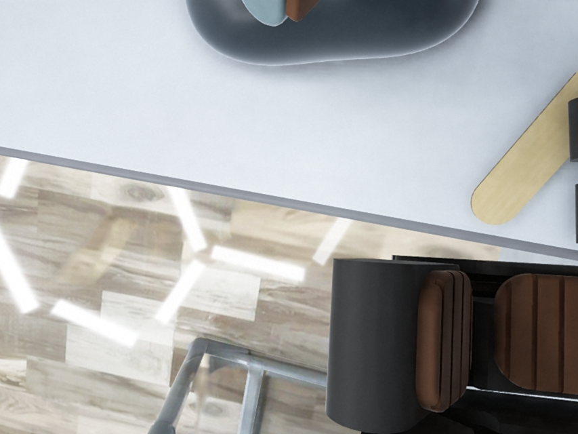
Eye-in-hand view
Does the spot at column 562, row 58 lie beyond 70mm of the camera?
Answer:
yes
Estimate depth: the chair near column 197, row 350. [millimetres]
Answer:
823mm from the camera.
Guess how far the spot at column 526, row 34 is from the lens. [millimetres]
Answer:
I'd say 139mm.
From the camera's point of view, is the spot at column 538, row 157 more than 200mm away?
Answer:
no
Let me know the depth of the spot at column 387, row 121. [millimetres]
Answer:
152mm.
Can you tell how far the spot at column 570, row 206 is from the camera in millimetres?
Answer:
Roughly 146mm.
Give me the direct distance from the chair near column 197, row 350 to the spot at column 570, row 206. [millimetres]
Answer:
782mm or so.
